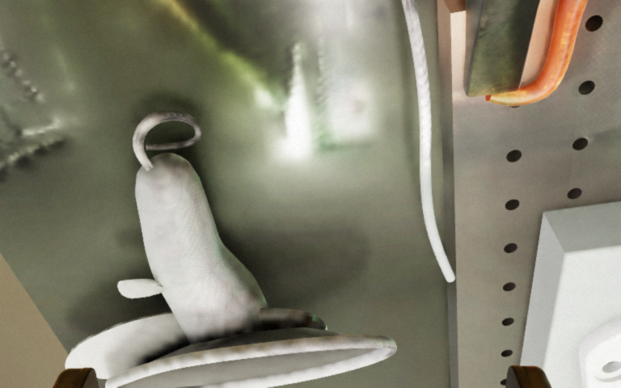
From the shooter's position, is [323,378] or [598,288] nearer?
[598,288]

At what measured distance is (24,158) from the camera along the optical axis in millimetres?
263

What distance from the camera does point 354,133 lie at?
269mm

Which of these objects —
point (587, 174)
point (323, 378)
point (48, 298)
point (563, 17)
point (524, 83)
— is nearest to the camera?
point (563, 17)

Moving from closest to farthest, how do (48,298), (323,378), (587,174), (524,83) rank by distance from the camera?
1. (524,83)
2. (587,174)
3. (48,298)
4. (323,378)

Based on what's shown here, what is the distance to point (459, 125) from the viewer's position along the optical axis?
246mm

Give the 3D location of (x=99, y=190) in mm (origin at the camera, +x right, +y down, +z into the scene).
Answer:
(-86, -1, 276)

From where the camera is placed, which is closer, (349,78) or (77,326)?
(349,78)

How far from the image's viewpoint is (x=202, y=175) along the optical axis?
0.905 ft

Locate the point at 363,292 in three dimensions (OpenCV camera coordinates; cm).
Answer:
(2.6, 4.7, 32.9)

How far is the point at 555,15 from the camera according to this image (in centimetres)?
21.7

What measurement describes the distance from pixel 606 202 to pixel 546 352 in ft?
0.23

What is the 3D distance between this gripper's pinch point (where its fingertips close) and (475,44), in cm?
11.7

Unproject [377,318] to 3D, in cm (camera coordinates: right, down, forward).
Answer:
(3.4, 6.3, 34.3)

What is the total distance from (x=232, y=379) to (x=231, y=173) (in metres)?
0.10

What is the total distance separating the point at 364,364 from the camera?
29.8 centimetres

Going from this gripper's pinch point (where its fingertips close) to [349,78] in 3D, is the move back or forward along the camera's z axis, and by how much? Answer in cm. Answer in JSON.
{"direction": "forward", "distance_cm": 9.7}

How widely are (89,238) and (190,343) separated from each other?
0.06m

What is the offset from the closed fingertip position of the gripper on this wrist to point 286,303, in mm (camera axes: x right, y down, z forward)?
(-10, 14, 175)

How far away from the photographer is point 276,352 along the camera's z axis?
262 millimetres

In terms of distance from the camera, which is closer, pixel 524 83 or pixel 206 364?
pixel 524 83

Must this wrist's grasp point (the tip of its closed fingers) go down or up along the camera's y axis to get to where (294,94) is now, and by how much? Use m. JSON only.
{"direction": "up", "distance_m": 0.076}

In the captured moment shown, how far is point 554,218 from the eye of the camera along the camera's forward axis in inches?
10.71

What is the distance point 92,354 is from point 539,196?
202 millimetres

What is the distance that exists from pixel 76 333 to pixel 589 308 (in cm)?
23.5

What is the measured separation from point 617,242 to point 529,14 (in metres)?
0.10

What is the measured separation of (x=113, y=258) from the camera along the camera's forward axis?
0.30 meters
